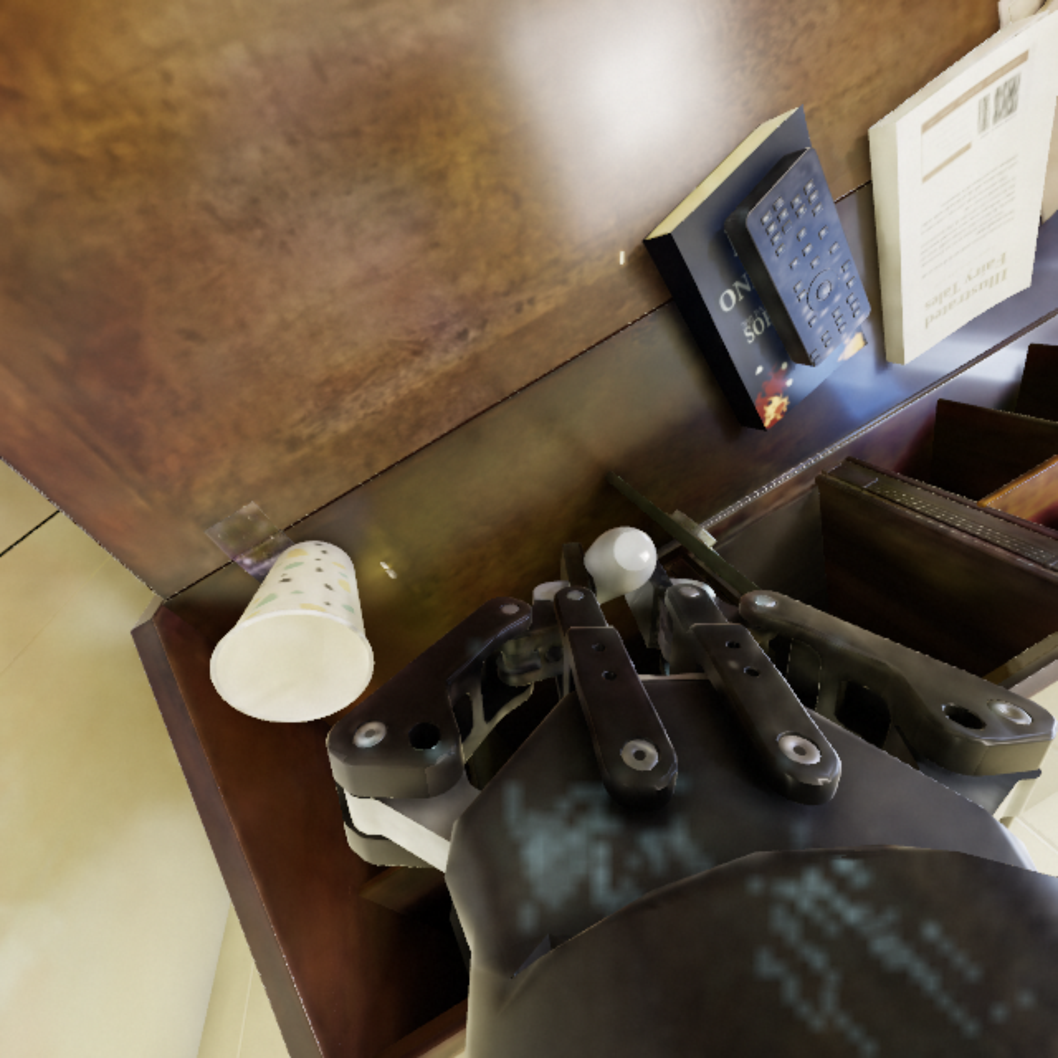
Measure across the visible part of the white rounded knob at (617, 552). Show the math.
Actual span ≈ 1.9 cm
Edge pixels: (608, 531), (633, 591)
Span in the image = sqrt((633 - 608)^2 + (591 - 531)^2) = 65 px
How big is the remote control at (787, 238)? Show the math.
Actual span ≈ 13.7 cm
Edge pixels: (765, 175), (828, 355)
Span in the image = sqrt((828 - 765)^2 + (355 - 175)^2) = 191 px
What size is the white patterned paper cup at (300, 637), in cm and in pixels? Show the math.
Actual span ≈ 8.9 cm
Edge pixels: (249, 601), (367, 684)
Span in the image = sqrt((367 - 249)^2 + (684 - 601)^2) = 144 px
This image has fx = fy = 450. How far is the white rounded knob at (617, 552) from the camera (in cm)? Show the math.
Distance from the camera = focal length * actual span / span in the image = 450 * 1.9 / 65 = 13.2 cm
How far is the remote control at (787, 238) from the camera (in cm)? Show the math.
Distance from the camera = focal length * actual span / span in the image = 450 * 13.7 / 191 = 32.3 cm
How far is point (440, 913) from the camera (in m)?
0.415
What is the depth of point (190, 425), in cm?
30.4
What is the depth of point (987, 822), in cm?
6.6
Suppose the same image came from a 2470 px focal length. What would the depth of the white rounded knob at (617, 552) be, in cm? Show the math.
Distance from the camera = focal length * actual span / span in the image = 2470 * 1.9 / 65 = 72.2 cm
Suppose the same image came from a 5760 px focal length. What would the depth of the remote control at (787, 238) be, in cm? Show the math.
Distance from the camera = focal length * actual span / span in the image = 5760 * 13.7 / 191 = 413.2 cm
